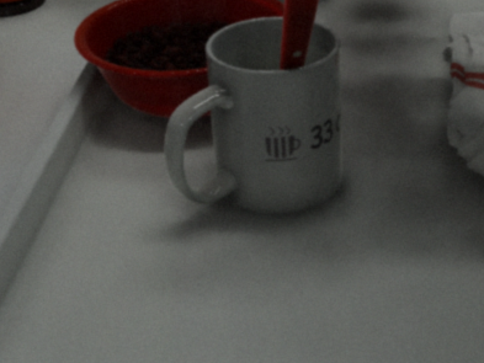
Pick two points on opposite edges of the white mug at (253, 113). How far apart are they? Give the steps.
True size ≈ 12.1 cm
Edges: (253, 18), (253, 210)
Size in the image = 210 − 18 = 192 px
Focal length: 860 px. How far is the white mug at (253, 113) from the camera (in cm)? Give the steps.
Depth = focal length × true size ÷ size in the image = 860 × 12.1 ÷ 192 = 54.2 cm
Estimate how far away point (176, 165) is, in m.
0.490
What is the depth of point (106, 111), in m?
0.647
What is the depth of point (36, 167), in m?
0.534
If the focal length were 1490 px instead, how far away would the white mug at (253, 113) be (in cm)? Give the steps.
Depth = focal length × true size ÷ size in the image = 1490 × 12.1 ÷ 192 = 93.9 cm
